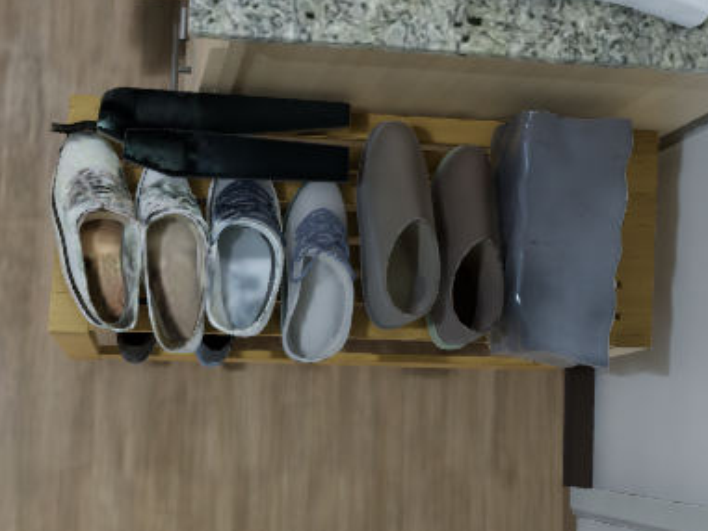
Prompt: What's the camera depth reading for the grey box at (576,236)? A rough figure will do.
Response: 5 feet.

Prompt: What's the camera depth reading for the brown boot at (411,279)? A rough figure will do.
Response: 5 feet.

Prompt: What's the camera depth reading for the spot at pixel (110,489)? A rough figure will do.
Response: 6 feet.

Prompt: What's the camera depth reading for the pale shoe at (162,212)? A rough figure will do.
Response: 5 feet.

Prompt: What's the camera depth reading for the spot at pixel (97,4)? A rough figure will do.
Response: 7 feet.

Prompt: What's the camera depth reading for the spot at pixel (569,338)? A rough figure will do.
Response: 5 feet.

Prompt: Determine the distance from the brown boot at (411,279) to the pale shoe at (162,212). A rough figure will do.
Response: 1 foot.

